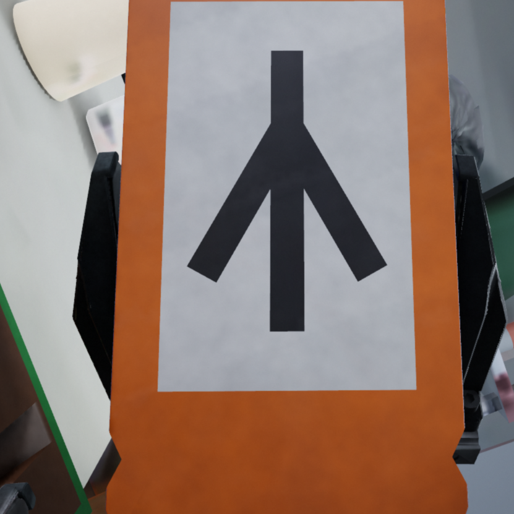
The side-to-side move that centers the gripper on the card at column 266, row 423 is 4 mm to the left.
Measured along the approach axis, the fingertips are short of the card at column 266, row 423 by 9 mm.
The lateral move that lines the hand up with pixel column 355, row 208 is 12 mm to the right.
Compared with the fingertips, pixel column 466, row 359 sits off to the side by 37 mm to the right.
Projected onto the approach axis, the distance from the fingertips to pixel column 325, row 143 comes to 47 mm.
